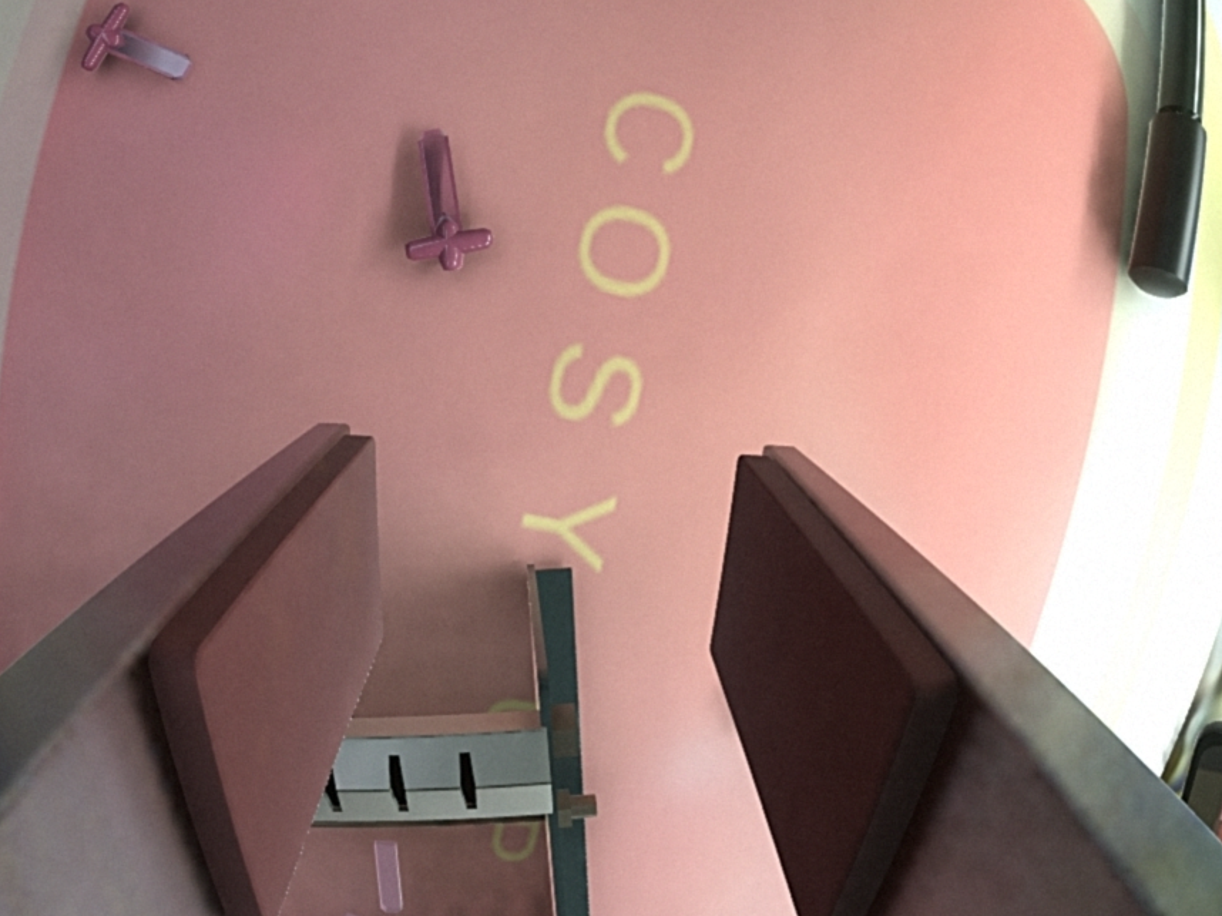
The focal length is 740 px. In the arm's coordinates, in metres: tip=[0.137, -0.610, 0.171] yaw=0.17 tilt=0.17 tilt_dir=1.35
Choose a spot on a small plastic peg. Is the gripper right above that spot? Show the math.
Small plastic peg: pixel (436, 160)
Going straight down, the gripper lands at: (524, 448)
Offset right in the image ≈ -0.021 m
Offset up in the image ≈ 0.060 m
Image right, in the arm's axes = (cos(yaw), sin(yaw)) = (cos(0.17), sin(0.17)) = (0.986, 0.169)
Image up, in the arm's axes = (-sin(yaw), cos(yaw)) = (-0.169, 0.986)
Move = offset right × image right + offset up × image up = -0.021 × (0.986, 0.169) + 0.060 × (-0.169, 0.986) = (-0.031, 0.056) m
Target = tip + move = (0.137, -0.610) + (-0.031, 0.056) = (0.106, -0.554) m
Length of the move = √((-0.031)² + 0.056²) = 0.064 m
Lined up (within 0.02 m)? 0.064 ≥ 0.02, so no
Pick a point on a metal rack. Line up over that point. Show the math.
Metal rack: pixel (509, 747)
Going straight down, the gripper lands at: (524, 448)
Offset right in the image ≈ -0.004 m
Offset up in the image ≈ -0.035 m
Image right, in the arm's axes = (cos(yaw), sin(yaw)) = (cos(0.17), sin(0.17)) = (0.986, 0.169)
Image up, in the arm's axes = (-sin(yaw), cos(yaw)) = (-0.169, 0.986)
Move = offset right × image right + offset up × image up = -0.004 × (0.986, 0.169) + (-0.035) × (-0.169, 0.986) = (0.002, -0.035) m
Target = tip + move = (0.137, -0.610) + (0.002, -0.035) = (0.139, -0.645) m
Length of the move = √(0.002² + (-0.035)²) = 0.035 m
Lined up before the move (within 0.02 m)? 0.035 ≥ 0.02, so no
